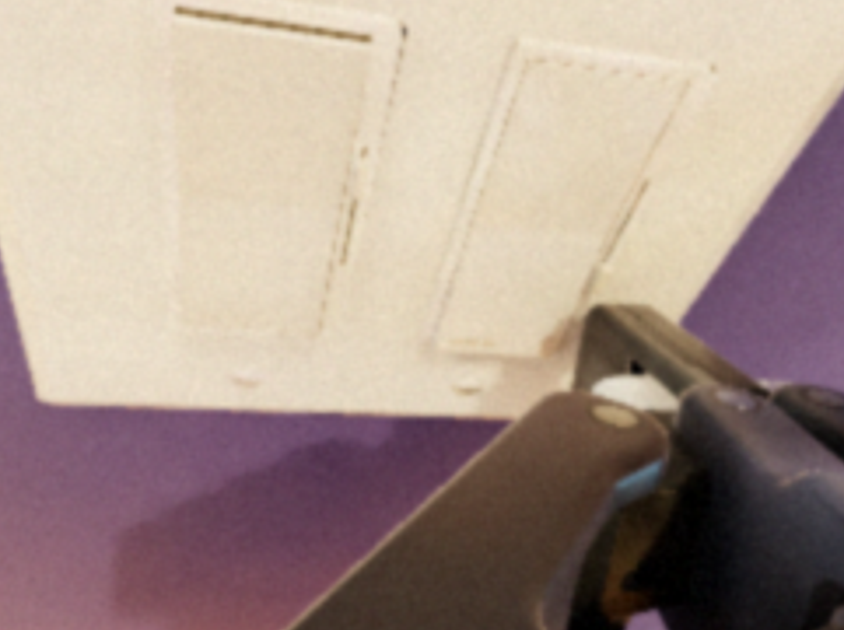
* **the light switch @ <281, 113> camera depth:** 9.9 cm
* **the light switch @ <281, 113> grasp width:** 2.4 cm
